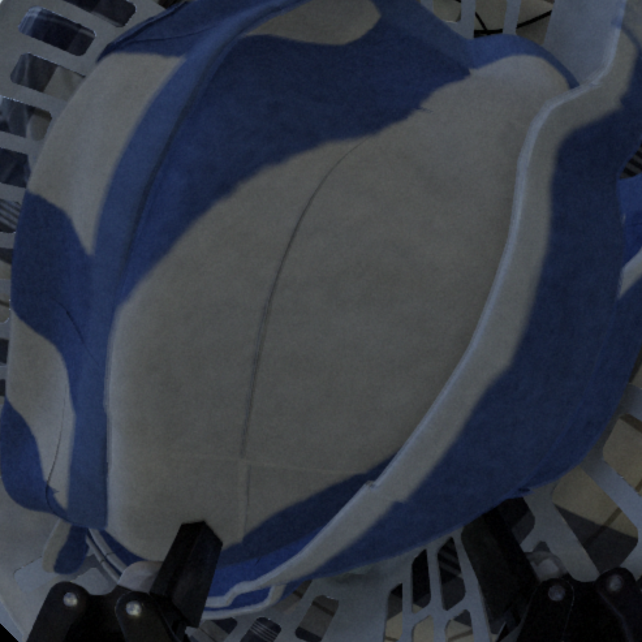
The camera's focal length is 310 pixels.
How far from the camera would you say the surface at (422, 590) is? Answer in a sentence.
From where the picture was taken, the surface at (422, 590) is about 19 centimeters away.
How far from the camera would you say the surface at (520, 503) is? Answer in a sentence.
From where the picture was taken, the surface at (520, 503) is about 16 centimeters away.
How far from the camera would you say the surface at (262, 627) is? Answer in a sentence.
From where the picture was taken, the surface at (262, 627) is about 26 centimeters away.
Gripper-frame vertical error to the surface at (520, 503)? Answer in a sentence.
In the tool frame, the up-or-down offset from the tool line to the surface at (520, 503) is 8 centimeters down.
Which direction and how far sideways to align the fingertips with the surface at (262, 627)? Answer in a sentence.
The off-center distance of the surface at (262, 627) from the gripper centerline is 10 centimeters left.
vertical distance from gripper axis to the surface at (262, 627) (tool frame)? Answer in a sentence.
According to the wrist camera, the surface at (262, 627) sits relative to the claw's center line at 38 centimeters down.
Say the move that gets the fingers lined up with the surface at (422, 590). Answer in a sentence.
For a straight-on approach to the surface at (422, 590), shift the end effector 8 centimeters right and 19 centimeters down.
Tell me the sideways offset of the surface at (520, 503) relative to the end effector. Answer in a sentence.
I need to move sideways to line up with the surface at (520, 503), and the move is 13 centimeters right.
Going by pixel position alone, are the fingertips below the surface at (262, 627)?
No.
